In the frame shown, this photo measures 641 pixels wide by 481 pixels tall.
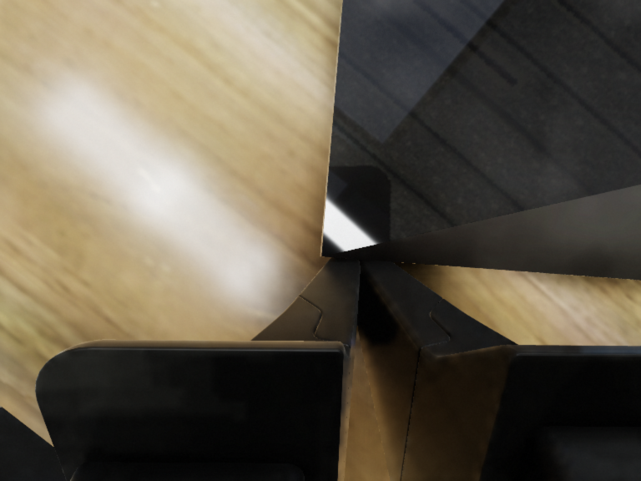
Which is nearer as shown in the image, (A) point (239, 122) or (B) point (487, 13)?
(B) point (487, 13)

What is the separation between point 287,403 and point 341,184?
6.3 centimetres

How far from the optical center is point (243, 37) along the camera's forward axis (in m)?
0.120

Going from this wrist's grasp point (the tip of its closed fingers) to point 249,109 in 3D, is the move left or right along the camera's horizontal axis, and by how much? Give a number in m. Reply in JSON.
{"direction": "left", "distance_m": 0.028}

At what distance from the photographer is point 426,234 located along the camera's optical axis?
3.85 inches

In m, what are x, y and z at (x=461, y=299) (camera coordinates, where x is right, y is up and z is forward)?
(0.040, -0.017, 0.123)

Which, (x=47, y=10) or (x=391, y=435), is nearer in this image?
(x=391, y=435)

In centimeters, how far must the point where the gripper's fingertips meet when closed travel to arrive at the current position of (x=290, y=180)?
2.9

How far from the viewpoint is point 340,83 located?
96 millimetres

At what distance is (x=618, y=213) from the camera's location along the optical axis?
0.099m

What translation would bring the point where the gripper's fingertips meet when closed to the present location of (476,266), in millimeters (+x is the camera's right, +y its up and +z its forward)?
(27, 1, -14)

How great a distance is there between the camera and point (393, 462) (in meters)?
0.080

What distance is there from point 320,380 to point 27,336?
0.342ft

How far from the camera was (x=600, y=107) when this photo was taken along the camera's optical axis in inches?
3.82

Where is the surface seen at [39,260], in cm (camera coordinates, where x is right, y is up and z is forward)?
(-7.2, -0.5, 11.3)

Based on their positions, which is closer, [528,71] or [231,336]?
[528,71]

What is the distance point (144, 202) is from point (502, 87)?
92 mm

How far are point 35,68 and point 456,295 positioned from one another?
0.420ft

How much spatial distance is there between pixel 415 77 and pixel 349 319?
0.188 feet

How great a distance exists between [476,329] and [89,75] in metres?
0.113

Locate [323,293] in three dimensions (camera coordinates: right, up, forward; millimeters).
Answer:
(1, -10, 81)

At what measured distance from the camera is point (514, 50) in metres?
0.096

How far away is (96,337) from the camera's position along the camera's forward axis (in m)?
0.113

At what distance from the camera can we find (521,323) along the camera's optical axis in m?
0.125

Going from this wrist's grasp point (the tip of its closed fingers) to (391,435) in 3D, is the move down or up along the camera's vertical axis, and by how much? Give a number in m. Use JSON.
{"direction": "down", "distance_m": 0.029}
